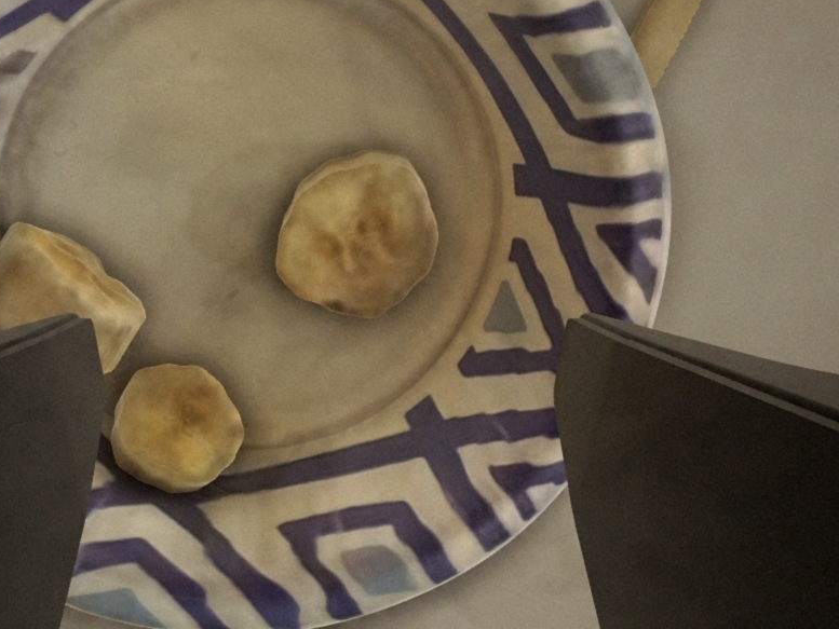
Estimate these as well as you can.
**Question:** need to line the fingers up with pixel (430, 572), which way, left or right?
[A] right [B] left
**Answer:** [A]

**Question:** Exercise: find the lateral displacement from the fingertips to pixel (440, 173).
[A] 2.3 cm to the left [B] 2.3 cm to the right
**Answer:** [B]

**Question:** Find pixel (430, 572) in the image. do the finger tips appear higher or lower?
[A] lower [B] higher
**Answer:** [B]

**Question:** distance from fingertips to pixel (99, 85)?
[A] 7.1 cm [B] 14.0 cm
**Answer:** [B]

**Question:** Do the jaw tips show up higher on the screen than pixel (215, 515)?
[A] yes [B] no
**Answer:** [A]

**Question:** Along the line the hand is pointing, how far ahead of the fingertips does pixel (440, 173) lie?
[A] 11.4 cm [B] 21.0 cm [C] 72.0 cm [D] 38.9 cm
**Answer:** [A]

